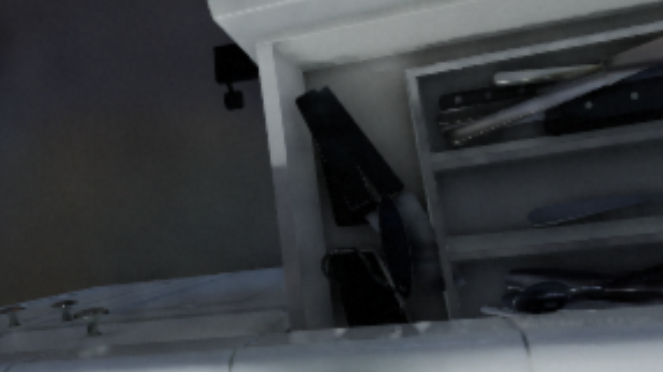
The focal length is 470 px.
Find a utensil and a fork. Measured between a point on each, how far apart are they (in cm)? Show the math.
Utensil: at (419, 241), depth ≈ 39.1 cm
Fork: at (576, 211), depth ≈ 38.3 cm
Offset across the image ≈ 13.0 cm
Depth offset = 39.1 - 38.3 = 0.8 cm
Total distance = √(offset across the image² + depth offset²) = √(13.0² + 0.8²) = 13.0 cm
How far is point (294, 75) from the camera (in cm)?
42.6
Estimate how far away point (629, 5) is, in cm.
37.6
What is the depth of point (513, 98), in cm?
39.7
